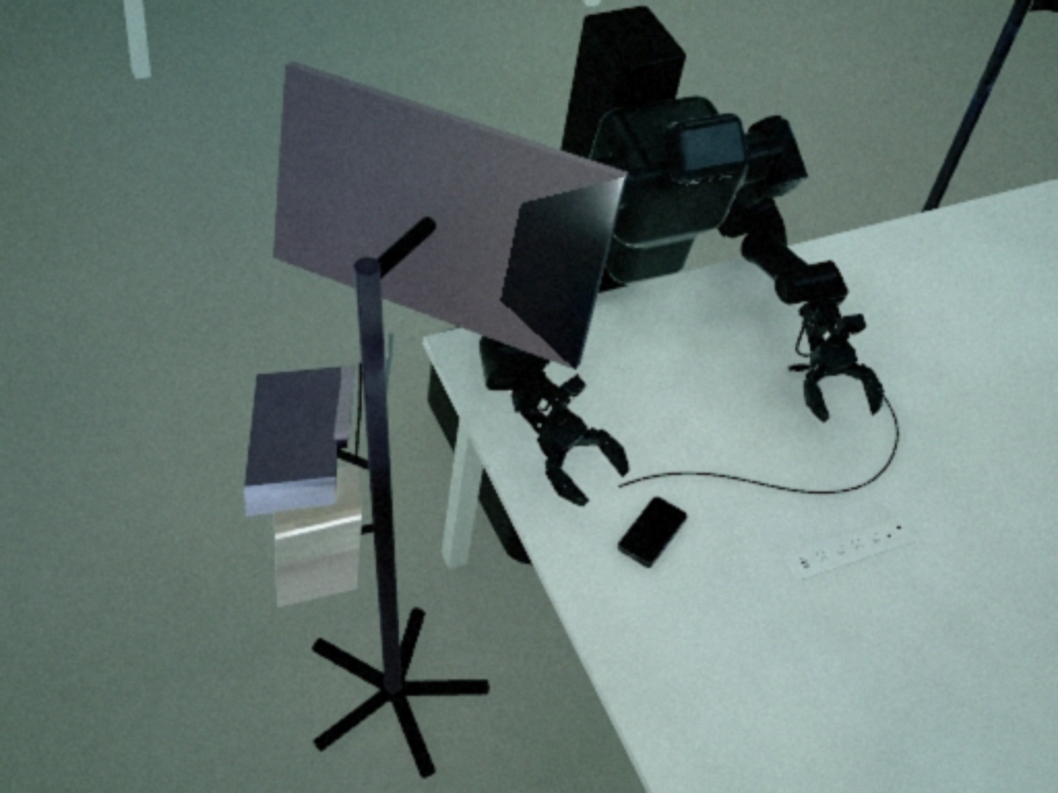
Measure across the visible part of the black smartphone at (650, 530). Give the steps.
True size ≈ 7.9 cm
Endpoints: (636, 520), (669, 544)
Size in pixels = √((669 − 636)² + (544 − 520)²) = 41 px
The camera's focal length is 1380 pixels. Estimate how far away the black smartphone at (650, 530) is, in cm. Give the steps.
Distance = focal length × true size ÷ size in pixels = 1380 × 7.9 ÷ 41 = 265.9 cm
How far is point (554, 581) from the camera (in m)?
2.577
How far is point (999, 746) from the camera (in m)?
2.470
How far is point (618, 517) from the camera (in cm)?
268.9
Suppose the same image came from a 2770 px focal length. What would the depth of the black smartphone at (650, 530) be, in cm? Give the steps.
Distance = focal length × true size ÷ size in pixels = 2770 × 7.9 ÷ 41 = 533.7 cm
